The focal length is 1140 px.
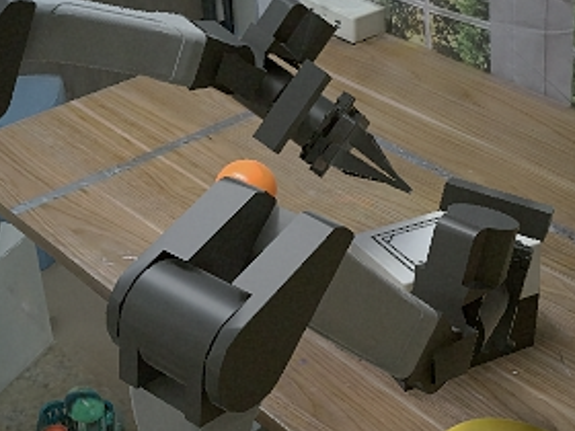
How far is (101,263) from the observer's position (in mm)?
1370

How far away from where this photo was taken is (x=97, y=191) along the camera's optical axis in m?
1.51

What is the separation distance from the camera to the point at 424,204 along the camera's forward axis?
4.774ft

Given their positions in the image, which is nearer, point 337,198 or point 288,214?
point 288,214

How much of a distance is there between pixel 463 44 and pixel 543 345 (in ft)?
2.28

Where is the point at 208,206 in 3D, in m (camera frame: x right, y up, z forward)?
(-0.047, 0.005, 0.676)

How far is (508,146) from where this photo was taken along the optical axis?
61.80 inches

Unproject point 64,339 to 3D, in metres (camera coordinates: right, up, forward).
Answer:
(-0.513, -0.286, 2.626)

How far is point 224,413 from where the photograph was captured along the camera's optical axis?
2.107ft

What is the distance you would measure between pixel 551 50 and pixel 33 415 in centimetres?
137.2

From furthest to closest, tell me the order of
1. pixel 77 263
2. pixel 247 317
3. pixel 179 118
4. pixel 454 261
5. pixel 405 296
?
pixel 179 118
pixel 77 263
pixel 454 261
pixel 405 296
pixel 247 317

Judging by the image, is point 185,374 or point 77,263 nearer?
point 185,374

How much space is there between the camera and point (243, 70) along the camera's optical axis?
1115 mm

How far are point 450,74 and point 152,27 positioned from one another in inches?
31.39

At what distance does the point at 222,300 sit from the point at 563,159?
3.308 ft

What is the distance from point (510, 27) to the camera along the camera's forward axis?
1686 millimetres

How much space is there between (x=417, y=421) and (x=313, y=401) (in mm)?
108

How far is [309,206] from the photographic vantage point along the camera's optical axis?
1.46 metres

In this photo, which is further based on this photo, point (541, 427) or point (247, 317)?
point (541, 427)

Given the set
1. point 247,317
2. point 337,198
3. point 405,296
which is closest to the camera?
point 247,317

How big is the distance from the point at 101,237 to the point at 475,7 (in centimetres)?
68.9

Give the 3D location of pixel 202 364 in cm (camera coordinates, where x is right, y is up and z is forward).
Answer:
(-4.6, -8.0, 61.0)

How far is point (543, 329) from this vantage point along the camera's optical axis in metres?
1.24
